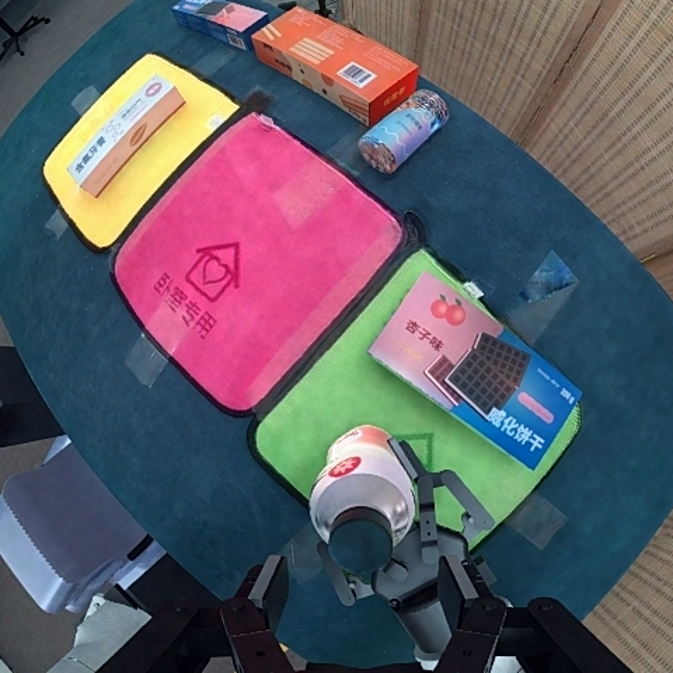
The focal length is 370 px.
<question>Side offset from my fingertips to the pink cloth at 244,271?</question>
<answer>left by 5.2 inches</answer>
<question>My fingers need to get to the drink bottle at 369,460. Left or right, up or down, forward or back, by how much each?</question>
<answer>right by 0.2 inches / up by 1.4 inches / forward by 2.7 inches</answer>
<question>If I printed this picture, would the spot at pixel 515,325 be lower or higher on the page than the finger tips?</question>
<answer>higher</answer>
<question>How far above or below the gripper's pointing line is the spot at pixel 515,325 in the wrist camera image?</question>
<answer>up by 5.3 inches</answer>
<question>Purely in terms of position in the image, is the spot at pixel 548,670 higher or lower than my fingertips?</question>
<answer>lower</answer>
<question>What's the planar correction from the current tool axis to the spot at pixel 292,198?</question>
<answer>left by 3.2 inches / up by 11.2 inches</answer>
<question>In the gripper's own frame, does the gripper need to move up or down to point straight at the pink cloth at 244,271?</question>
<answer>up</answer>
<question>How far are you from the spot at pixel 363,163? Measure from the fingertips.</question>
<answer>16.3 inches</answer>
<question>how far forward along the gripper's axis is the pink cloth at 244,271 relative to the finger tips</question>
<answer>9.7 inches</answer>
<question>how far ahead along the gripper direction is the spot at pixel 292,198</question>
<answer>9.7 inches</answer>
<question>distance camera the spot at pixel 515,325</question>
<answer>15.4 inches</answer>
